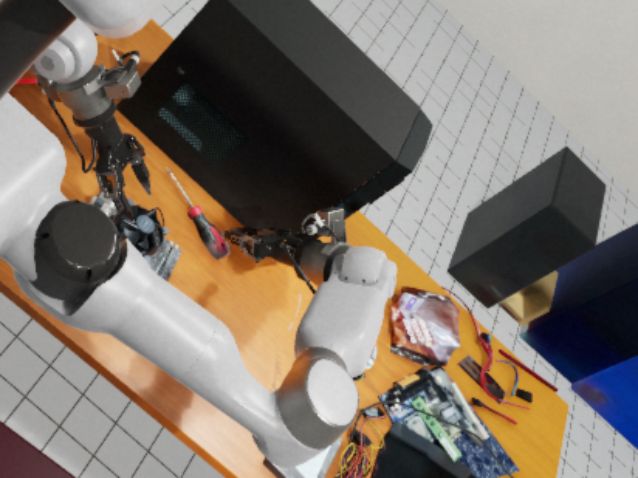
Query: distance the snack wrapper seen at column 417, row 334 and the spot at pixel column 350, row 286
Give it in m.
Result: About 0.55 m.
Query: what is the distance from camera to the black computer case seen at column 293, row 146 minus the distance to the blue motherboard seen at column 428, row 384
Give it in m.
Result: About -0.26 m.
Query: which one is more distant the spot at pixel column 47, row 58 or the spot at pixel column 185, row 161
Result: The spot at pixel column 185, row 161.
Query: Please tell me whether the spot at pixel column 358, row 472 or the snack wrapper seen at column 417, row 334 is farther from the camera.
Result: The snack wrapper seen at column 417, row 334.
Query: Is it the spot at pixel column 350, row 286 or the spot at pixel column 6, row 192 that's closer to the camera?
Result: The spot at pixel column 6, row 192.
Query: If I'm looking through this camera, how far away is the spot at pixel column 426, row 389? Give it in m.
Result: About 1.81 m.
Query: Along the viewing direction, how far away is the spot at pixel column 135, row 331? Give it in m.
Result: About 0.99 m.
